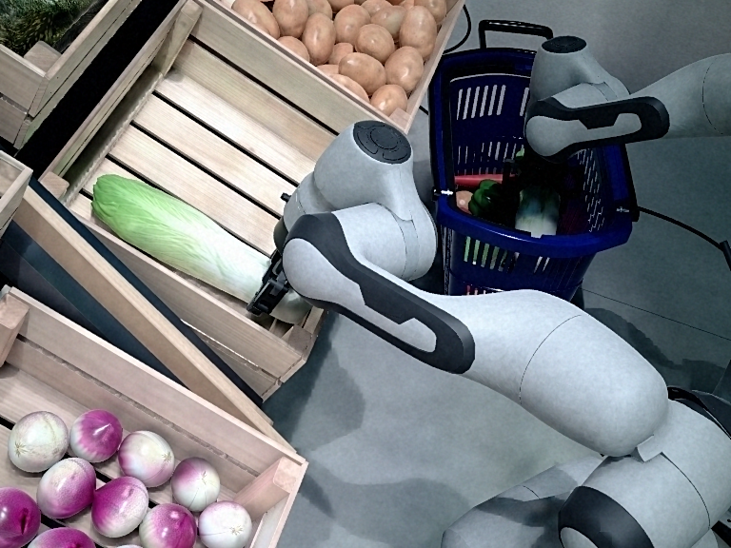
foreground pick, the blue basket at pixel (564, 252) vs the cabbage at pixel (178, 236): The cabbage.
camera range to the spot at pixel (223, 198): 4.8 ft.
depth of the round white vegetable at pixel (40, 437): 3.6 ft.
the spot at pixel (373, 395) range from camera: 6.0 ft.
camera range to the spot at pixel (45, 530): 3.6 ft.
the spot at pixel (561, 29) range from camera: 8.5 ft.
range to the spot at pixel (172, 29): 4.7 ft.
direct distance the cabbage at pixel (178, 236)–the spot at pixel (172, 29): 1.1 ft.
